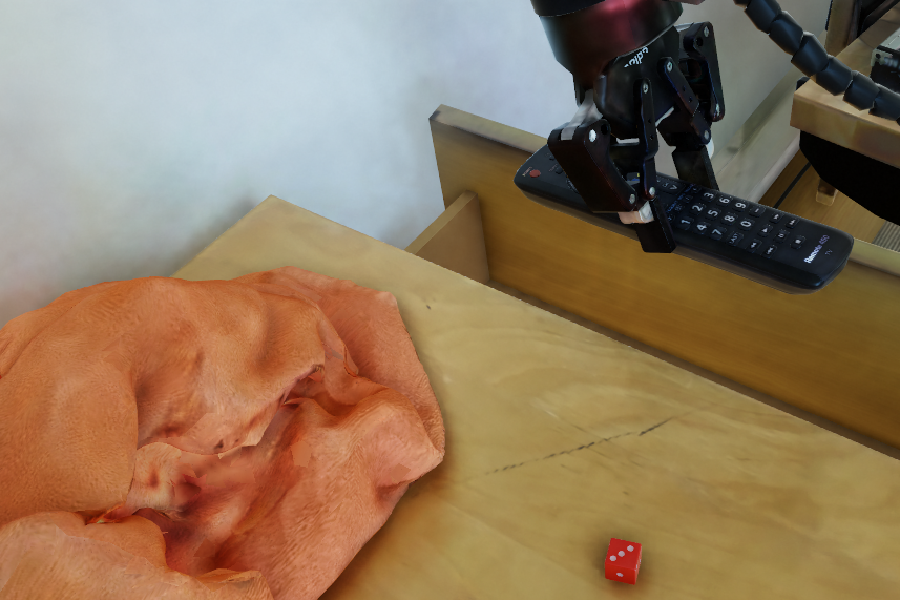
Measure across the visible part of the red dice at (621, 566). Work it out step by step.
True size ≈ 2.0 cm
Edge pixels: (618, 581), (627, 541)
Apparent size = √((627 - 618)² + (581 - 541)²) = 41 px
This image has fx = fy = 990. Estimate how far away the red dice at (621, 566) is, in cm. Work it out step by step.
Depth = focal length · true size / apparent size = 990 · 2.0 / 41 = 48.3 cm
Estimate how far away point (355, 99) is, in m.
0.85
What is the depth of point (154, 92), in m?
0.68
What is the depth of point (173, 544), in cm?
48.7
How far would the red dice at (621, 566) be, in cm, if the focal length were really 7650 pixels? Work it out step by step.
Depth = focal length · true size / apparent size = 7650 · 2.0 / 41 = 373.2 cm
